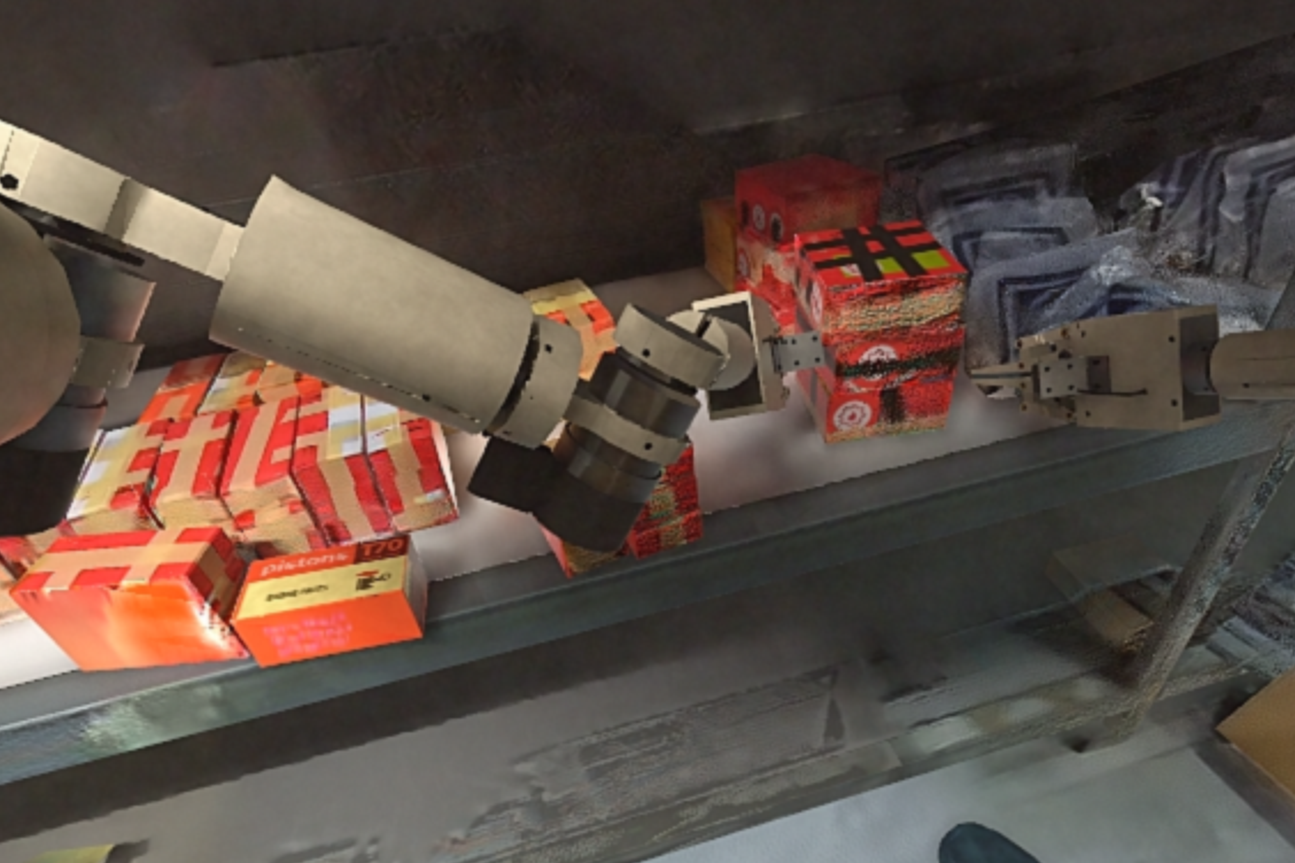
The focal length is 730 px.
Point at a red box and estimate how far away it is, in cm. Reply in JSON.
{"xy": [843, 271], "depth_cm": 61.8}
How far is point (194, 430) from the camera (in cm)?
64.9
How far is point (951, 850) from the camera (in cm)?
93.3
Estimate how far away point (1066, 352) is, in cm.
57.0
